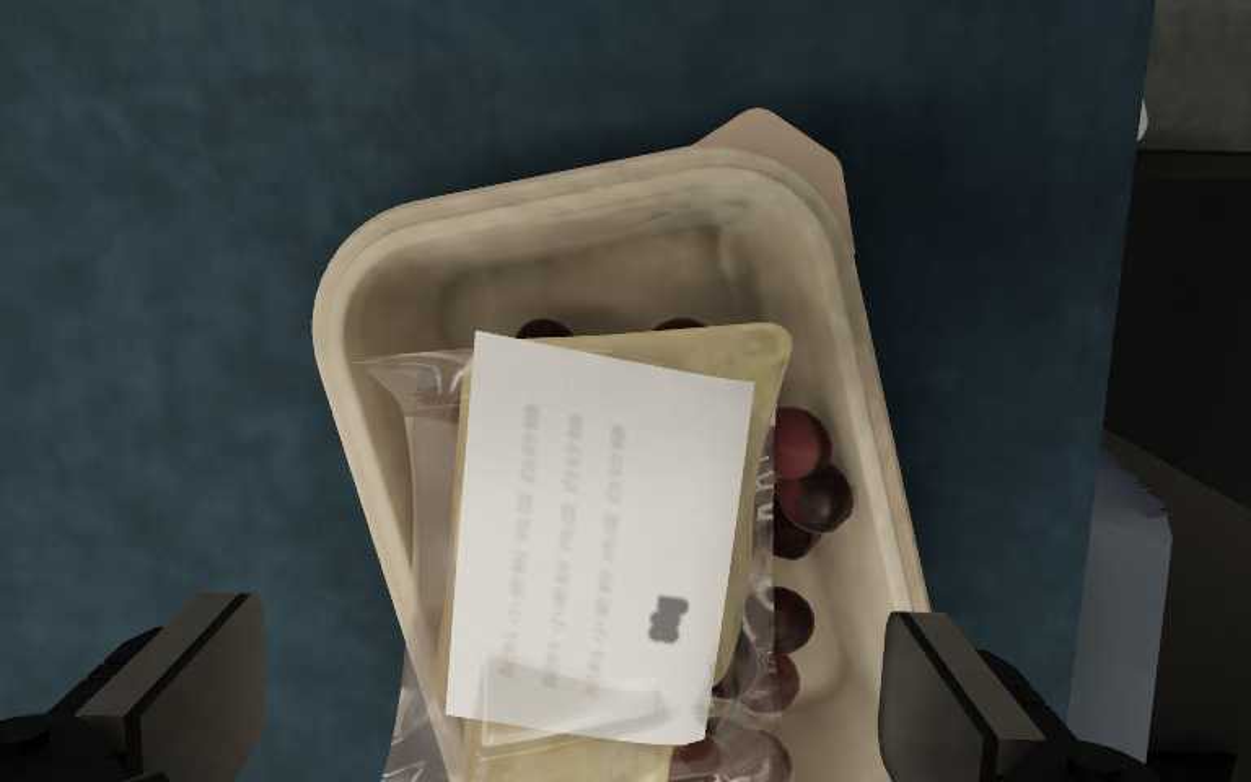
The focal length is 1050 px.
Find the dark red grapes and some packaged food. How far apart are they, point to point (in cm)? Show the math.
Dark red grapes: pixel (815, 486), depth ≈ 24.7 cm
Packaged food: pixel (530, 546), depth ≈ 20.9 cm
Gap in the image plane ≈ 6.4 cm
Depth gap = 24.7 - 20.9 = 3.8 cm
Straight-line distance = √(gap in the image plane² + depth gap²) = √(6.4² + 3.8²) = 7.4 cm
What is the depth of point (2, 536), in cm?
31.2
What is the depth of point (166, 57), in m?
0.28
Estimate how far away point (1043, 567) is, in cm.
30.6
